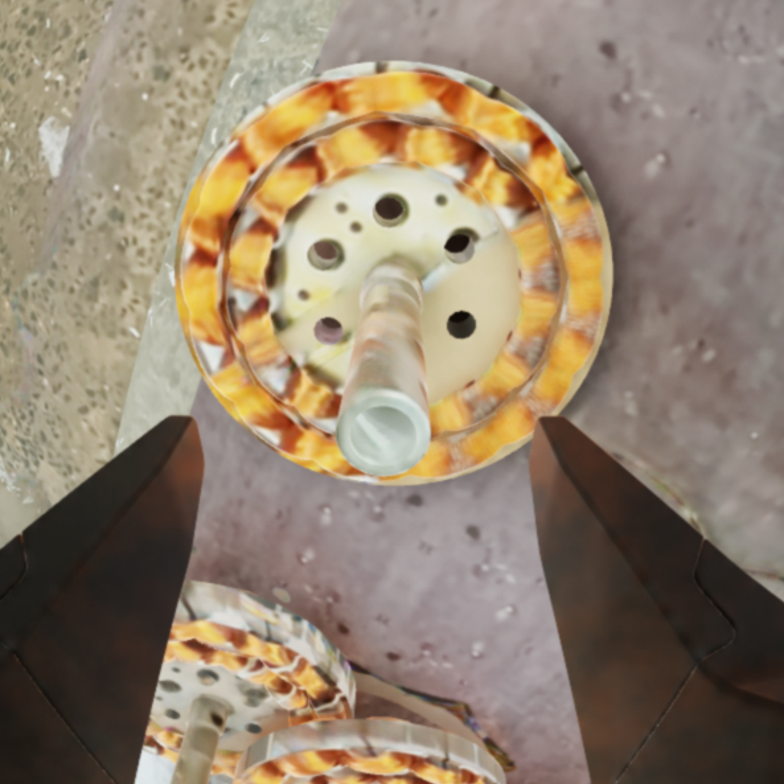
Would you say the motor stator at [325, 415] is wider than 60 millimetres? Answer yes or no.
Yes.

